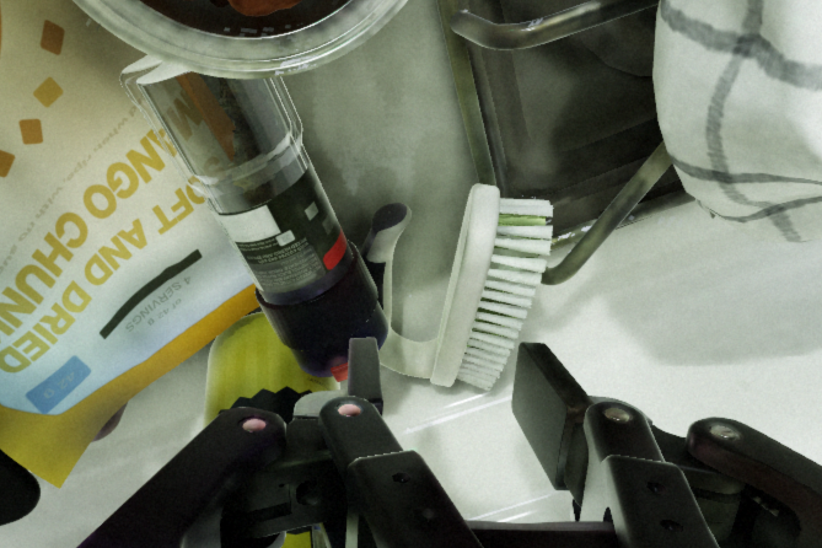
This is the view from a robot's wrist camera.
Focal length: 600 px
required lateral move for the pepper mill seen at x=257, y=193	left
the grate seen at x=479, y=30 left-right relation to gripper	right
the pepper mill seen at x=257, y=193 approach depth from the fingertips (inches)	1.0
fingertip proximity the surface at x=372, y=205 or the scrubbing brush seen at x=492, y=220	scrubbing brush
